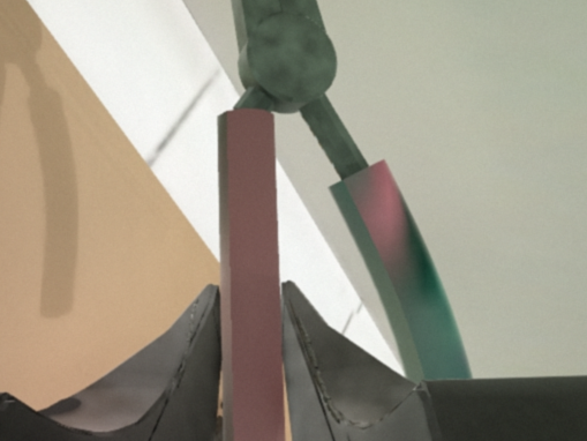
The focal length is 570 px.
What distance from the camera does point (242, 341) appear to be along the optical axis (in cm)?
13.8

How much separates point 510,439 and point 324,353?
0.206 ft

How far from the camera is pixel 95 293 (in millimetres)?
322

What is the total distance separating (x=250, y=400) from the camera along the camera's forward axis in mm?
136

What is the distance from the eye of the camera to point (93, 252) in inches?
12.49

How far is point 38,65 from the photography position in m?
0.275

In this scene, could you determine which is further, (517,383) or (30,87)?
(30,87)

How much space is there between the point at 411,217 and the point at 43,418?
5.22 inches

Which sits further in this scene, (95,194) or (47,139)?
(95,194)

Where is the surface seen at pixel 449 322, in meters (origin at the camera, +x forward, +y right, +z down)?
(0.156, 0.042, 0.027)

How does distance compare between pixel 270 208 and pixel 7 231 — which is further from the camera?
pixel 7 231

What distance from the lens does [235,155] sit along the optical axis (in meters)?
0.145

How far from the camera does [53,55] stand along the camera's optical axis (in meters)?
0.280

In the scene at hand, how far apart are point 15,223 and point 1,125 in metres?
0.048

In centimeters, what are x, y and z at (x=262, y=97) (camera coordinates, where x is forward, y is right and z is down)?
(15.1, -0.8, -3.3)

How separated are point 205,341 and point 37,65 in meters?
0.219

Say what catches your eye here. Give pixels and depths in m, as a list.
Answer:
- pink-and-teal handled pliers (403,264): 0.154 m

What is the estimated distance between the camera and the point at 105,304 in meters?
0.329
